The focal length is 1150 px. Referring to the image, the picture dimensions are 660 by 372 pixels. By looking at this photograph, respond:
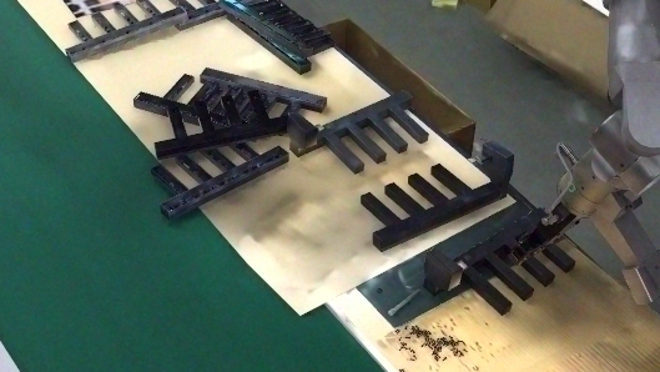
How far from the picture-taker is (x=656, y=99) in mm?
1175

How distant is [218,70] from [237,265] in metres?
0.412

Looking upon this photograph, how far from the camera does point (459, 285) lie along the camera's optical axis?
1.498 m

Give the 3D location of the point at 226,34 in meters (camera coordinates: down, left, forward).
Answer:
(-0.254, 0.172, 1.923)

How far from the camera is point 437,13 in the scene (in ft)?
10.694

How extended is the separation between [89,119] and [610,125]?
2.812 feet

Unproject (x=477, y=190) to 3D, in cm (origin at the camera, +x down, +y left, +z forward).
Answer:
(0.6, -20.7, 160.7)

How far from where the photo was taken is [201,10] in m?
1.955

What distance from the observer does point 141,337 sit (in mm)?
1425

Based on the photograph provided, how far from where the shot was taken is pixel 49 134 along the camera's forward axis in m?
1.718

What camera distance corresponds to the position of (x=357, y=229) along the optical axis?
5.159 feet

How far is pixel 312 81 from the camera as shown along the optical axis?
182.8cm
